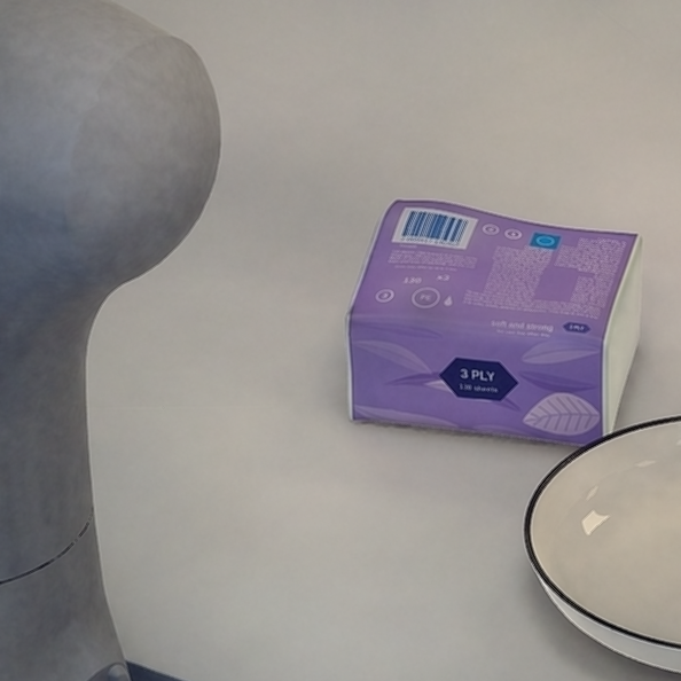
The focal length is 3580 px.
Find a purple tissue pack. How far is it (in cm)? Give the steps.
Pixel: (421, 357)
Edges: (348, 305), (639, 337)
Apparent size = √((639 - 348)² + (337 - 305)²) = 293 px
True size ≈ 14.5 cm
Depth = focal length × true size / apparent size = 3580 × 14.5 / 293 = 177.2 cm
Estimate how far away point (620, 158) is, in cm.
190.6
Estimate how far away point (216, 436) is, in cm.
168.2
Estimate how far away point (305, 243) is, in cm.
183.1
